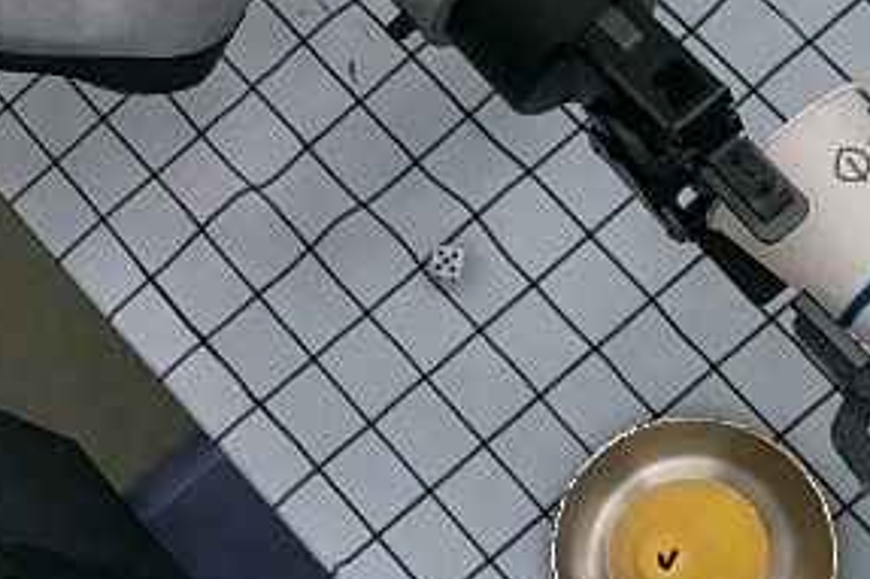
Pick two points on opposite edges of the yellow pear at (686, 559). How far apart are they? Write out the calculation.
Real size ≈ 7.4 cm
Endpoints: (607, 559), (766, 559)
Apparent size = 766 - 607 = 159 px
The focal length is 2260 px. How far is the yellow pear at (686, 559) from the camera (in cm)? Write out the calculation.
Distance from the camera = focal length × real size / apparent size = 2260 × 7.4 / 159 = 105.2 cm
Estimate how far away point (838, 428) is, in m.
0.85
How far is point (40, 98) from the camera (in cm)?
127.7
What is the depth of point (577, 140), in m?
1.18
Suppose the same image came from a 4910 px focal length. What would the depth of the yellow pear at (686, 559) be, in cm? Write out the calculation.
Distance from the camera = focal length × real size / apparent size = 4910 × 7.4 / 159 = 228.5 cm
